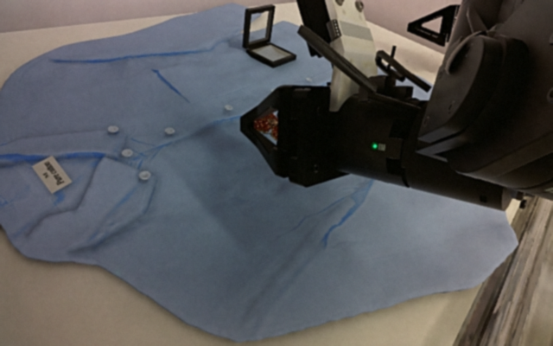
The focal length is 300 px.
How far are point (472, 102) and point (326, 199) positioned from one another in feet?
0.766

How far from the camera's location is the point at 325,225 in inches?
11.56

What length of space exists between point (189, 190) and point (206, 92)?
0.651 feet

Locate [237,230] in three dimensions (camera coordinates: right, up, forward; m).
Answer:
(-0.037, -0.054, 0.281)

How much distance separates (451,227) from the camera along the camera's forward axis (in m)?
0.323

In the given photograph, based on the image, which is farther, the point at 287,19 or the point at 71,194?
the point at 287,19

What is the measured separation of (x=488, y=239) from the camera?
0.310m

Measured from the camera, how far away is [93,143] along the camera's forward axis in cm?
31.4

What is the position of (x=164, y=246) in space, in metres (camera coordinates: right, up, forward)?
(-0.096, -0.062, 0.258)

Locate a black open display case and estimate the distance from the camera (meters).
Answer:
[256,35], 0.561 meters

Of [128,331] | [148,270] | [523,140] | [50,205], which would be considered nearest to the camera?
[523,140]

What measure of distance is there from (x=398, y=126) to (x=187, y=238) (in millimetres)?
194

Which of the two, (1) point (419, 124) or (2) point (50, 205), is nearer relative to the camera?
(1) point (419, 124)

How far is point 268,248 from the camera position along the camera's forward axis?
27.1 cm

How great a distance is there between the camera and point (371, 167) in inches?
7.56

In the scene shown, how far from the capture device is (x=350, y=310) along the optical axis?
0.791 feet

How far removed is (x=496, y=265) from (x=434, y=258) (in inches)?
2.26

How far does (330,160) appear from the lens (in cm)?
21.6
